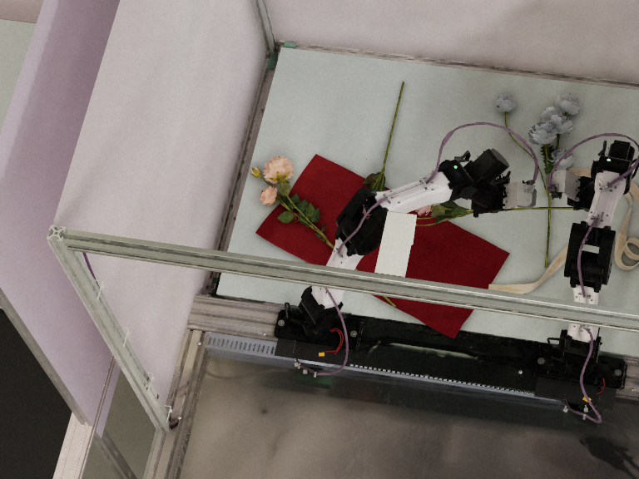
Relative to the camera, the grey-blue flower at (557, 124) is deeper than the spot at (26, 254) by 0.70m.
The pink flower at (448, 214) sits 4.28m from the camera.
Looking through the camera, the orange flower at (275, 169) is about 4.40m away.
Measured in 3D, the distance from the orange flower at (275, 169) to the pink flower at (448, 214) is 0.44m.
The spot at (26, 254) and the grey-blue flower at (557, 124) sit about 1.39m from each other.
